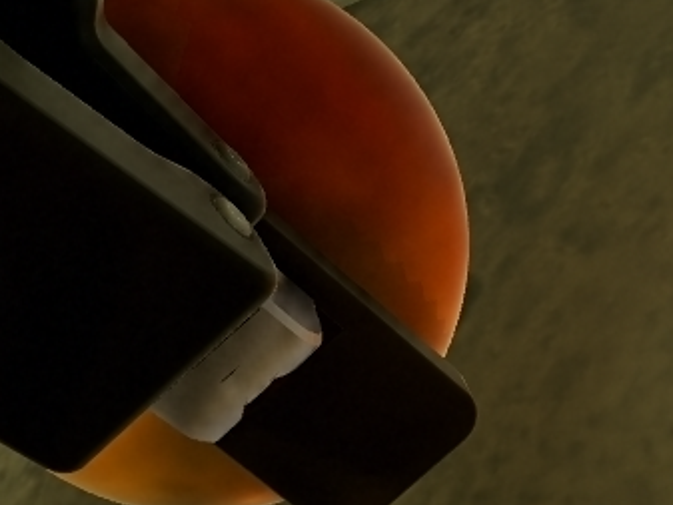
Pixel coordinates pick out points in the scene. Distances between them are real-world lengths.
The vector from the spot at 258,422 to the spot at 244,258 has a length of 2 in.
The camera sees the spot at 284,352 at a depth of 10 in.
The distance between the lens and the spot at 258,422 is 11 in.
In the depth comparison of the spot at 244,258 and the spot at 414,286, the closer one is the spot at 244,258.
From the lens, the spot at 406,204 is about 11 in away.
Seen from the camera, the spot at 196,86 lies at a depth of 11 in.
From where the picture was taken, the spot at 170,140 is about 10 in away.
